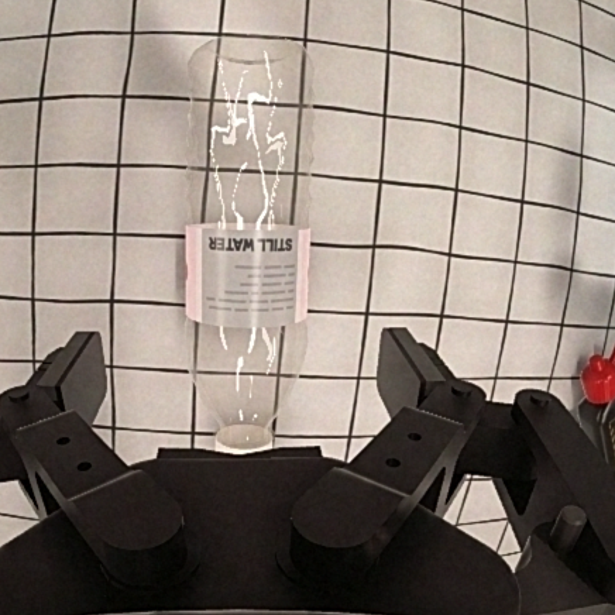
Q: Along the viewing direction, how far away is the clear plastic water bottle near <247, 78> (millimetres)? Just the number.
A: 193
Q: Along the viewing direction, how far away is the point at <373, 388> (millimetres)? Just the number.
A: 295
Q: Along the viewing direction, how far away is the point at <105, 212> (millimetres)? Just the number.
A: 259
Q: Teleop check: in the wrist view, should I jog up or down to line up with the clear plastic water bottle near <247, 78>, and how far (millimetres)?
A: 89 up
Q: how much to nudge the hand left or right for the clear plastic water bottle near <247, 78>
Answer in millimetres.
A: 3 to the right
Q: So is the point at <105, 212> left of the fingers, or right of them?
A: left
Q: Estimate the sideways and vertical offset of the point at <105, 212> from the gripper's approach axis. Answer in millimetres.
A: 74 to the left; 25 up
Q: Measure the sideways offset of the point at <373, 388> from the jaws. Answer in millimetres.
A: 78 to the right
